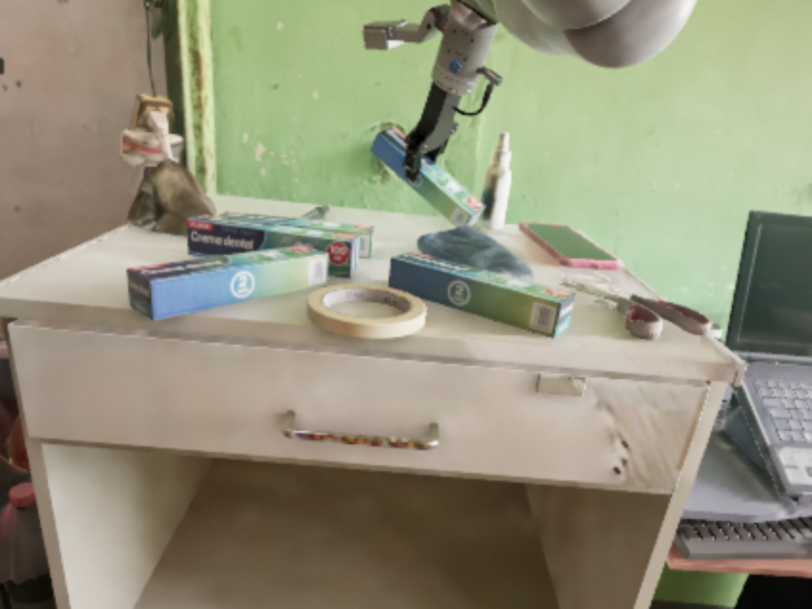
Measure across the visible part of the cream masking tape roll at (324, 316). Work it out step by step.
Real size: about 10.2 cm
Edge pixels: (306, 311), (424, 311)
Size in the image = 424 - 306 = 118 px
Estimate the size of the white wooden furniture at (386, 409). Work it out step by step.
Real size: about 59.9 cm
Edge pixels: (17, 377), (693, 436)
Size in the image = sqrt((693 - 17)^2 + (436 - 377)^2) = 679 px
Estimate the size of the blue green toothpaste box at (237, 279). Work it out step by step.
Real size: about 18.4 cm
Edge pixels: (128, 296), (327, 267)
Size in the image = sqrt((327 - 128)^2 + (296 - 267)^2) = 201 px
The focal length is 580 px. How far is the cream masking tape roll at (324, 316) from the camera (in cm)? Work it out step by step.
Distance from the camera = focal length * real size / size in the image = 580 * 10.2 / 118 = 50.1 cm
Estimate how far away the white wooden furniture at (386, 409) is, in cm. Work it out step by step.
Distance from the camera = focal length * real size / size in the image = 580 * 59.9 / 679 = 51.2 cm
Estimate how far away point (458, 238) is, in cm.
73.1
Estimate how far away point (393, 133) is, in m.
0.840
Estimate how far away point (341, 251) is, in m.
0.608
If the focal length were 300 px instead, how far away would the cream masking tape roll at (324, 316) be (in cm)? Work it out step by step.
Distance from the camera = focal length * real size / size in the image = 300 * 10.2 / 118 = 25.9 cm
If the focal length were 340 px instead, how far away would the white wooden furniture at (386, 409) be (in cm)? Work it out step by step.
Distance from the camera = focal length * real size / size in the image = 340 * 59.9 / 679 = 30.0 cm
